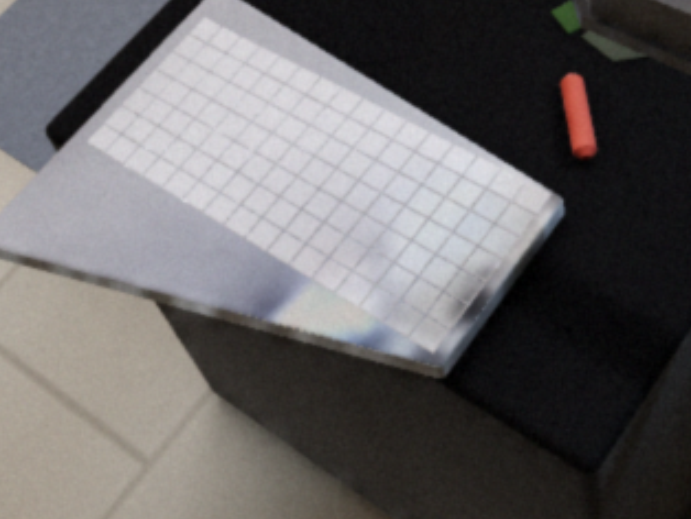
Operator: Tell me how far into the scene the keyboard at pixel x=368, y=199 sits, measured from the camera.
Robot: 79.5 centimeters.
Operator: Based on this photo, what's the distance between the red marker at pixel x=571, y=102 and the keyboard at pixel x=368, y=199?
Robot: 15.5 centimeters.
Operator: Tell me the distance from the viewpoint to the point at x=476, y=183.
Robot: 78.8 centimeters.
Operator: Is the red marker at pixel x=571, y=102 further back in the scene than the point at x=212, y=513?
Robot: No.
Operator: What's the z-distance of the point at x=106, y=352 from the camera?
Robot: 138.3 centimeters.
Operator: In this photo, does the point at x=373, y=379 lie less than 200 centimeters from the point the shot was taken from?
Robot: Yes.
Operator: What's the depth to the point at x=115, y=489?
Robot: 129.9 centimeters.
